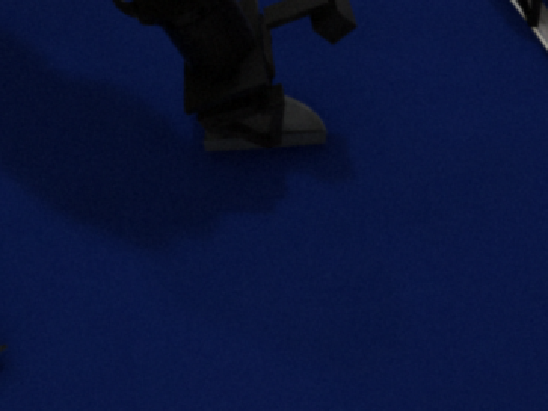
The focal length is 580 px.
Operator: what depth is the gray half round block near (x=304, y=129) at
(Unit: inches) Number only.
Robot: 19.5
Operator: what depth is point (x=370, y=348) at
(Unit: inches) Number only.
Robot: 16.6
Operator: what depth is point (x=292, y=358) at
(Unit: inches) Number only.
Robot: 16.5
